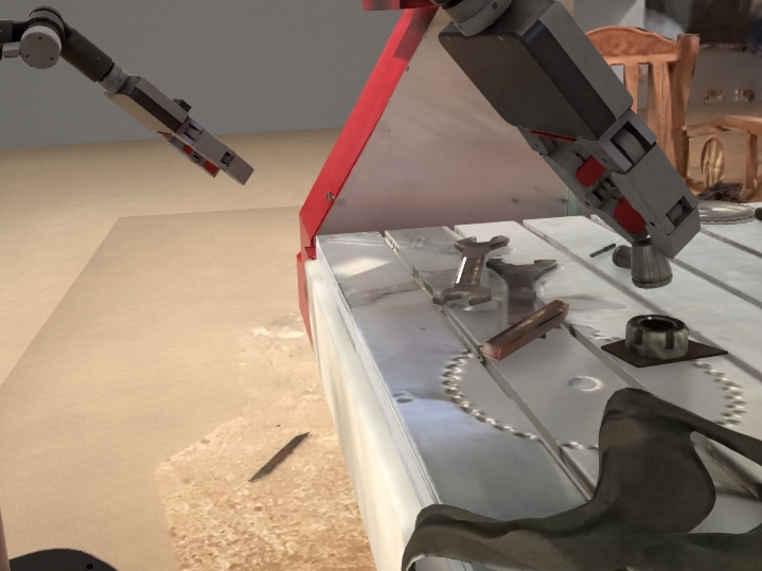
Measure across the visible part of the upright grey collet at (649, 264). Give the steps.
Real size ≈ 4.6 cm
Edge pixels: (645, 237), (653, 288)
Size in pixels = sqrt((653 - 645)^2 + (288 - 237)^2) = 52 px
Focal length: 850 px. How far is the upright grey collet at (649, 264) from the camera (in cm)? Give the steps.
Distance from the camera = focal length * real size / size in pixels = 850 * 4.6 / 52 = 75.2 cm
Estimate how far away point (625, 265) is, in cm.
85.1
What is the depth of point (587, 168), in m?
0.758
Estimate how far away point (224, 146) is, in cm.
147.7
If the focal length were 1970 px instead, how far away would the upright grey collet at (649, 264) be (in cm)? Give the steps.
Distance from the camera = focal length * real size / size in pixels = 1970 * 4.6 / 52 = 174.3 cm
